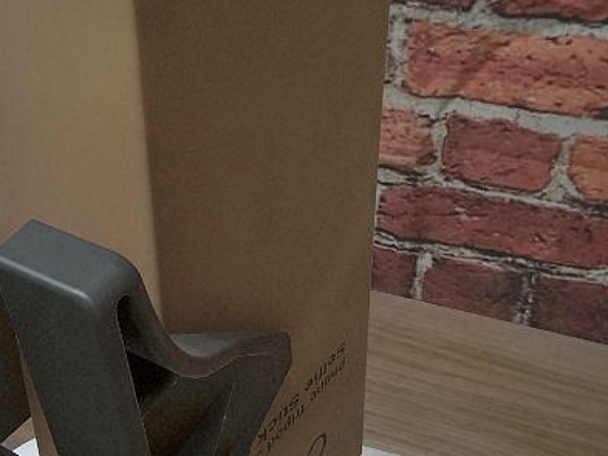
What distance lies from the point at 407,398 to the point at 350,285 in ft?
1.494

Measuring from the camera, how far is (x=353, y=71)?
23.0cm

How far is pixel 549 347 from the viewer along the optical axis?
76.3cm

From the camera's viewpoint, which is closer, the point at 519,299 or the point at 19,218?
the point at 19,218

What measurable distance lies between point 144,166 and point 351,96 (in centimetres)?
8.0

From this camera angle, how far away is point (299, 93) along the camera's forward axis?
0.687 ft

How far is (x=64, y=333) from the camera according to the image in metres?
0.131

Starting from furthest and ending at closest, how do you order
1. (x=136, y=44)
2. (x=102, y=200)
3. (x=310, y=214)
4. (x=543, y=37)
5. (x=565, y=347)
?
(x=565, y=347) > (x=543, y=37) > (x=310, y=214) > (x=102, y=200) > (x=136, y=44)

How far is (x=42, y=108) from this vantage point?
176 mm

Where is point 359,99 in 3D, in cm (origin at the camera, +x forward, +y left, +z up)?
(23.8, -1.4, 3.3)

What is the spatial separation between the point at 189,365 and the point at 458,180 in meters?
0.591

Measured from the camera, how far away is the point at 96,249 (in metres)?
0.131

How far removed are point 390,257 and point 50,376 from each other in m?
0.657

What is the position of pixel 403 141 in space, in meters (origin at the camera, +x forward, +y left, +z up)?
(0.714, -0.077, 0.068)

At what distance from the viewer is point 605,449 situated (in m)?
0.676

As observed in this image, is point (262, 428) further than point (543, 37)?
No

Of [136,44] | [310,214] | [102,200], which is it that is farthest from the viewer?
[310,214]

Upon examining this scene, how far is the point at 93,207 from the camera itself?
0.598ft

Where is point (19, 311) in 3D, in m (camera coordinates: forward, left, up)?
(0.135, 0.042, -0.012)

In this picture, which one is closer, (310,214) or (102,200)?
(102,200)

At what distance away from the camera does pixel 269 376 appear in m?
0.230

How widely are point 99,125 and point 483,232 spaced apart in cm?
61.1

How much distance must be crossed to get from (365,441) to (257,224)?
0.486 meters
